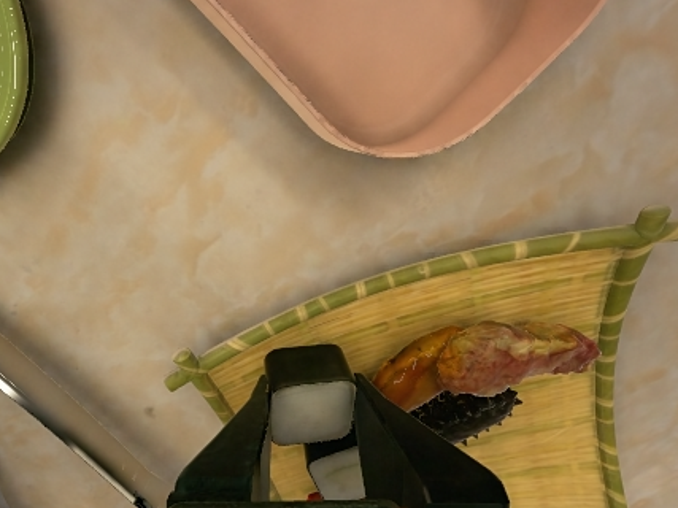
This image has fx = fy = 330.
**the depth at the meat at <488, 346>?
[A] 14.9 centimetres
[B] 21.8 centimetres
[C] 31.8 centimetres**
[A]

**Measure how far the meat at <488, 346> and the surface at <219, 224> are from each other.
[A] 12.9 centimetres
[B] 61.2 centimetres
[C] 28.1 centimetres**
[A]

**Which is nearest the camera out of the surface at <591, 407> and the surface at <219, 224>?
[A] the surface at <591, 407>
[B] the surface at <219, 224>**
[B]

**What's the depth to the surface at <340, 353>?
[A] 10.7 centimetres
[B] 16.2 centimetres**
[B]

